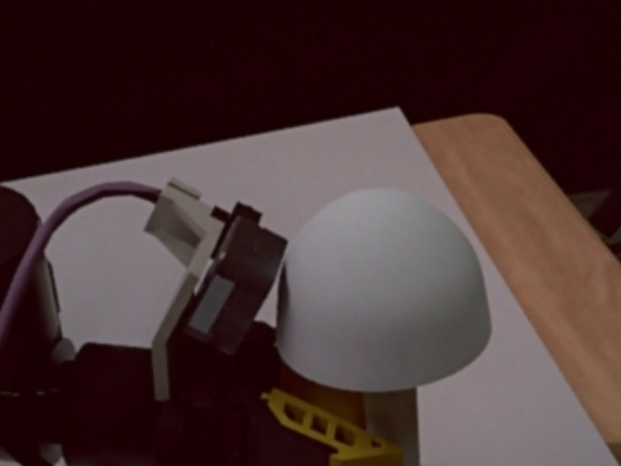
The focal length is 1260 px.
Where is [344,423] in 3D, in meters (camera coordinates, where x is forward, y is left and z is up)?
(0.524, -0.014, -0.080)

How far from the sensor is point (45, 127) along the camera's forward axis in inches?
84.06

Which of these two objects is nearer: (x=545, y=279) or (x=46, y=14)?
(x=545, y=279)

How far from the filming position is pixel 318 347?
482 mm

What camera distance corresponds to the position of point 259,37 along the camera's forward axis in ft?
6.86

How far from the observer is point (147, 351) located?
54.8cm

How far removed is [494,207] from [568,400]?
11.86 inches

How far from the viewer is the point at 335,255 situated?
1.566ft

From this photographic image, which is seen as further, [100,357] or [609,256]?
[609,256]

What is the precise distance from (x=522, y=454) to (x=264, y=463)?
273 millimetres

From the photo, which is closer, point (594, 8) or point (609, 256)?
point (609, 256)

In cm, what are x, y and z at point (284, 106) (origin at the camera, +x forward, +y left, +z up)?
(215.6, 4.4, 21.6)

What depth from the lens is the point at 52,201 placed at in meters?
1.13

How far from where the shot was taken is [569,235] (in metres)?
0.99

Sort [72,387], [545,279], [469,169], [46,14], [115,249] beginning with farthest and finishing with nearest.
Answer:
[46,14] → [469,169] → [115,249] → [545,279] → [72,387]

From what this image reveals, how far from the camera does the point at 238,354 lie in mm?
551

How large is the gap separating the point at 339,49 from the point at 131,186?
5.388 feet

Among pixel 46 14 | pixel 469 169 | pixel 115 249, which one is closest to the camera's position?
pixel 115 249

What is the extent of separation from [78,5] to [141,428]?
1.63 metres

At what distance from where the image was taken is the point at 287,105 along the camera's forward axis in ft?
7.07

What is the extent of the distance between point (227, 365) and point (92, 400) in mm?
58

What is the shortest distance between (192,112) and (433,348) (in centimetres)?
171.5

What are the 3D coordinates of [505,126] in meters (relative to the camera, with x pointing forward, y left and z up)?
(1.190, -0.185, 0.101)
